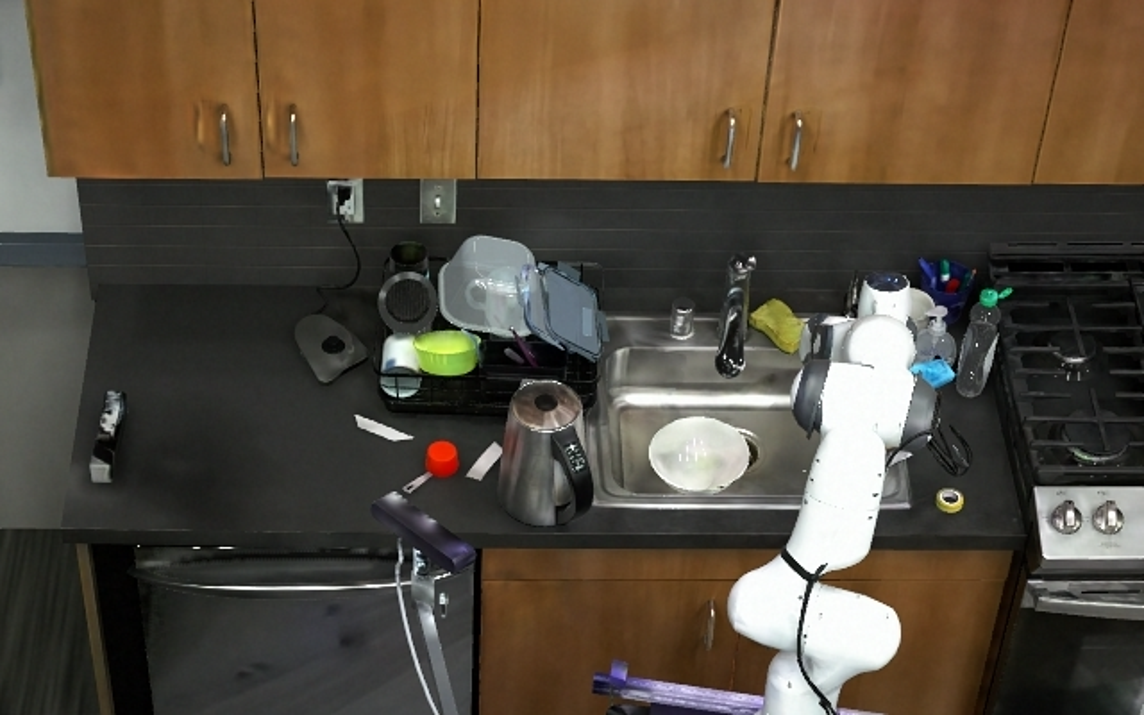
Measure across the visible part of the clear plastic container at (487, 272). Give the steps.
Real span ~ 19.0 cm
Edges: (460, 246), (525, 335)
Span in the image = sqrt((525 - 460)**2 + (335 - 246)**2) = 110 px
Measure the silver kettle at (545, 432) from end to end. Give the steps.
Real span ~ 25.2 cm
Edges: (545, 381), (545, 527)
Span in the image = 527 - 381 = 146 px
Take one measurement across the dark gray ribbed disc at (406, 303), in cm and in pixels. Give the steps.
Real span ~ 11.7 cm
Edges: (402, 334), (412, 271)
Span in the image = sqrt((412 - 402)**2 + (334 - 271)**2) = 64 px
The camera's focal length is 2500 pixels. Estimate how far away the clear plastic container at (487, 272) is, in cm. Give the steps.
Distance = focal length * real span / span in the image = 2500 * 19.0 / 110 = 431.8 cm
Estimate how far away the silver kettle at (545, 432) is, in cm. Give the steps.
Distance = focal length * real span / span in the image = 2500 * 25.2 / 146 = 431.5 cm
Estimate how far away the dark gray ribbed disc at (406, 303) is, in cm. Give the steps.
Distance = focal length * real span / span in the image = 2500 * 11.7 / 64 = 457.0 cm
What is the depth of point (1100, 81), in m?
3.958
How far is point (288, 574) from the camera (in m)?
4.234
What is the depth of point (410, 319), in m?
4.338
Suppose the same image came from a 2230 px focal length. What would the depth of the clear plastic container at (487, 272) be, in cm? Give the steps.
Distance = focal length * real span / span in the image = 2230 * 19.0 / 110 = 385.2 cm
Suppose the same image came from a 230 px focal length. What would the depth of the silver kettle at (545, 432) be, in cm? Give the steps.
Distance = focal length * real span / span in the image = 230 * 25.2 / 146 = 39.7 cm
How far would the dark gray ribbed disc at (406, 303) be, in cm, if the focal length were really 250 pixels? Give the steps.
Distance = focal length * real span / span in the image = 250 * 11.7 / 64 = 45.7 cm
